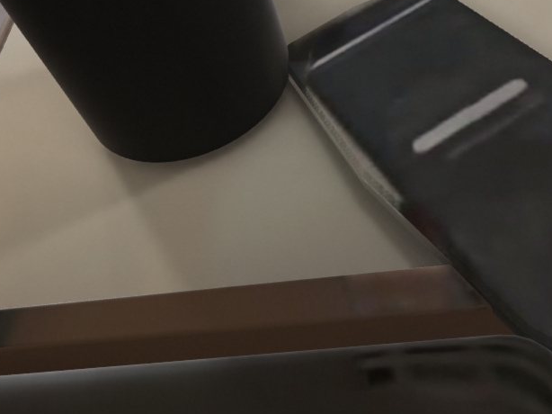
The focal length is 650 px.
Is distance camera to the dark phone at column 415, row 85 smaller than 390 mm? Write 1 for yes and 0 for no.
1
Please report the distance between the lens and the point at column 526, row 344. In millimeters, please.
181 mm
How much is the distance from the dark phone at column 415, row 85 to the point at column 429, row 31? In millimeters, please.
36 mm
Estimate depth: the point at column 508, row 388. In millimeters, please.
170 mm
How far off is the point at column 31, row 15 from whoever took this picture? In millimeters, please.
232 mm
